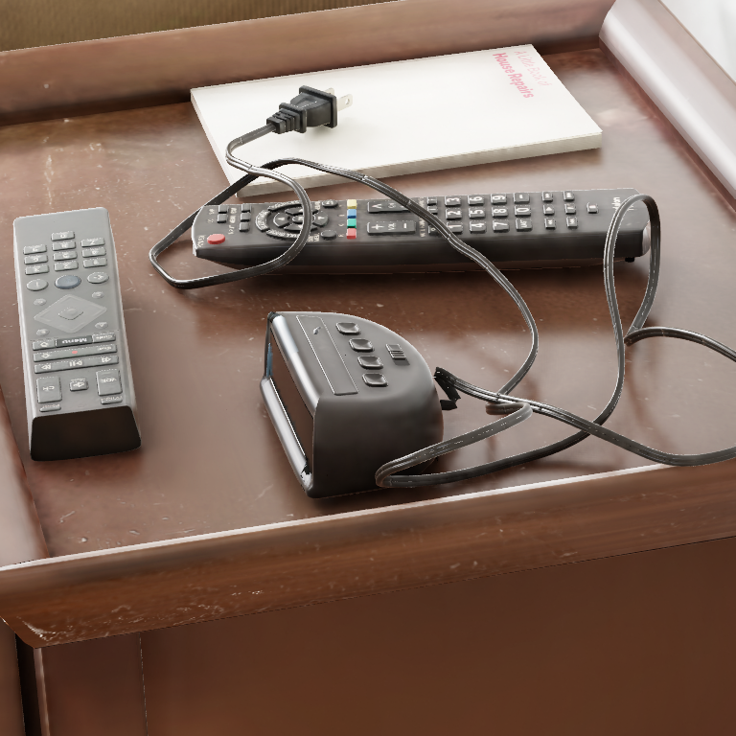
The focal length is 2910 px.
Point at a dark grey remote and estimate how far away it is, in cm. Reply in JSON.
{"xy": [76, 250], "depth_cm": 132.7}
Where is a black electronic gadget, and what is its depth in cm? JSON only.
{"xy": [348, 416], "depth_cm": 115.9}
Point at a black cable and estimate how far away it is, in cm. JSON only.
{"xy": [306, 115], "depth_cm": 145.7}
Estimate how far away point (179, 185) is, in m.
1.44
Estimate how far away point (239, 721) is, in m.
1.19
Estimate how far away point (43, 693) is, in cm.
115.9
